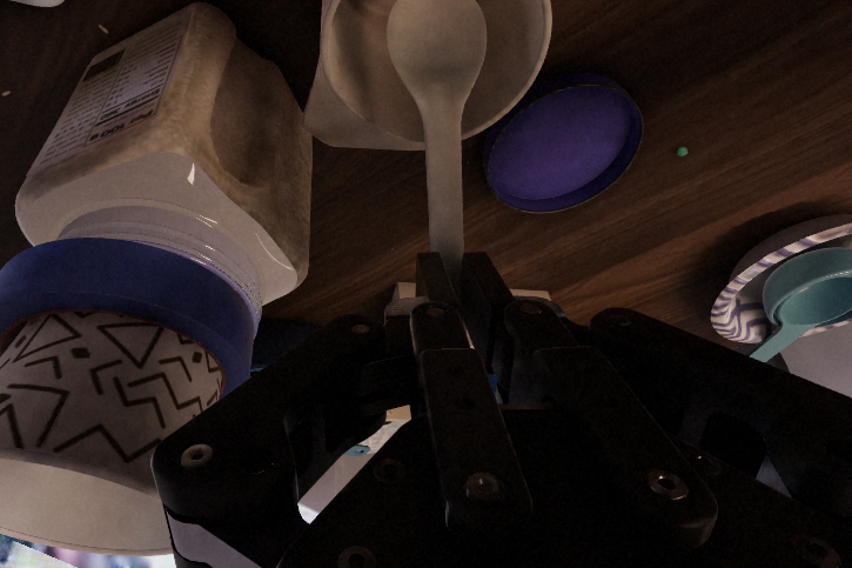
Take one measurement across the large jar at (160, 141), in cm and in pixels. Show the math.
True size ≈ 11.9 cm
Edges: (68, 103), (309, 203)
Size in pixels = √((309 − 68)² + (203 − 103)²) = 261 px
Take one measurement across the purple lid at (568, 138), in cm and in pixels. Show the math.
True size ≈ 9.5 cm
Edges: (504, 203), (620, 87)
Size in pixels = √((620 − 504)² + (203 − 87)²) = 164 px
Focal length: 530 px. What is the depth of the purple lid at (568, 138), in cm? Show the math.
Depth = focal length × true size ÷ size in pixels = 530 × 9.5 ÷ 164 = 30.7 cm
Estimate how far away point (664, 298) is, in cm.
47.2
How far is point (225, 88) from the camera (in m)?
0.255
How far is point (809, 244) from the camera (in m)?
0.368
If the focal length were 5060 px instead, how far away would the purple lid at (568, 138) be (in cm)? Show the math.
Depth = focal length × true size ÷ size in pixels = 5060 × 9.5 ÷ 164 = 293.1 cm
